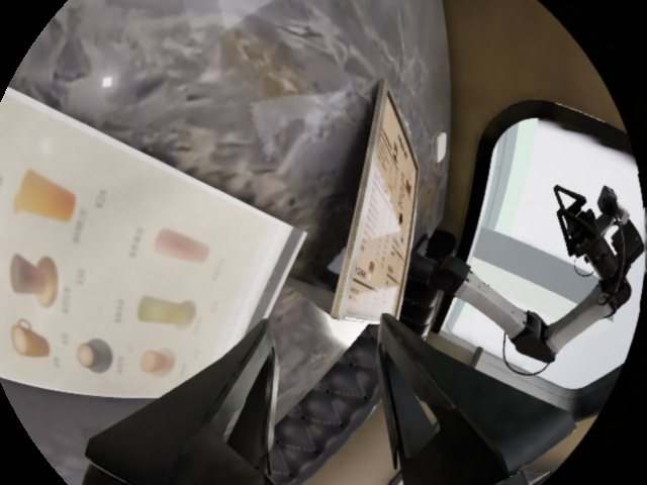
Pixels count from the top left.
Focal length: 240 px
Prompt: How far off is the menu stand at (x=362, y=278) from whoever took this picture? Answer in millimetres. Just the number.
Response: 240

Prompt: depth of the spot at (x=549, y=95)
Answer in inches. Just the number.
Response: 11.8

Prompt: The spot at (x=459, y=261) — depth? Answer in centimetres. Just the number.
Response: 52.2

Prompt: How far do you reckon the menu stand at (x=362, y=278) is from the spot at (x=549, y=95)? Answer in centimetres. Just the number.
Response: 59.8

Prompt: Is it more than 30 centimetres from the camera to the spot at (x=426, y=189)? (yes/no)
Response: Yes

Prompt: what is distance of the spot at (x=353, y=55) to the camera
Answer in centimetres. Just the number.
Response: 21.8

